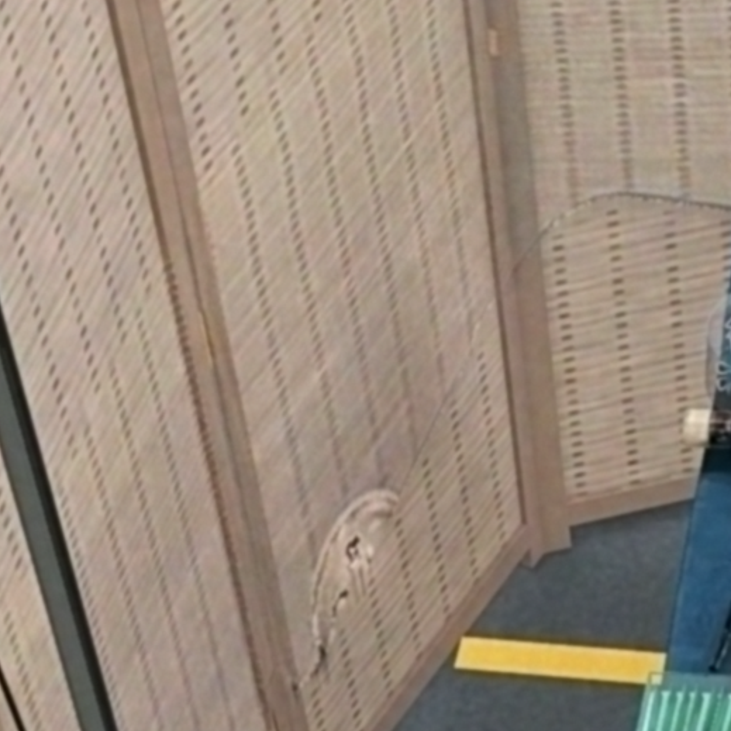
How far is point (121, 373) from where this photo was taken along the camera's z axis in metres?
2.598

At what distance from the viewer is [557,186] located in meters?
3.171

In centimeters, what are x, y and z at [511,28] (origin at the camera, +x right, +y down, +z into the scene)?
(13.5, -30.9, 303.5)

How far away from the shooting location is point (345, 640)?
314.1 cm

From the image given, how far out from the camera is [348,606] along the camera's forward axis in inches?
123.10

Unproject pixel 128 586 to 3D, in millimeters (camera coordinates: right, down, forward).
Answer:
(-193, 180, 2657)

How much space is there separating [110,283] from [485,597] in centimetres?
92.9

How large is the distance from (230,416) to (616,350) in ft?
2.043

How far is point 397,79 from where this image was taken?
2.929m

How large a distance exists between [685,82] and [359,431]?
17.97 inches

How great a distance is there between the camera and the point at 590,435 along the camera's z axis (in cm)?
338.6

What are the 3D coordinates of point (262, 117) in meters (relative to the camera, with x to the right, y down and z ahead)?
(-0.086, -0.207, 2.750)

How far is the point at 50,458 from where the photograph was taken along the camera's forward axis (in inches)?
97.42

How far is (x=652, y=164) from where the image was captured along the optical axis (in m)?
3.175

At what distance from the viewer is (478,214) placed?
3136mm
